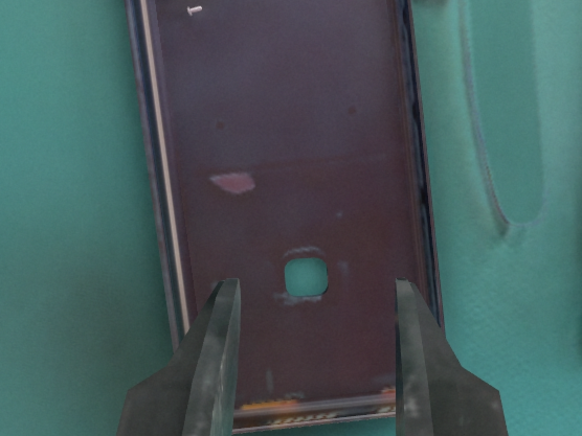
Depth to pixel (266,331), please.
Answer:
22.5 cm
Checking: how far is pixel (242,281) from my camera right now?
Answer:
22.4 cm
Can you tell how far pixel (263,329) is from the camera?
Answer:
22.5 cm
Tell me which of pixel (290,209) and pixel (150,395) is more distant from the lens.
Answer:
pixel (290,209)
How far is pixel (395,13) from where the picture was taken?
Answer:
21.3 cm
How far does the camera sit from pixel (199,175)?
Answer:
22.1 cm
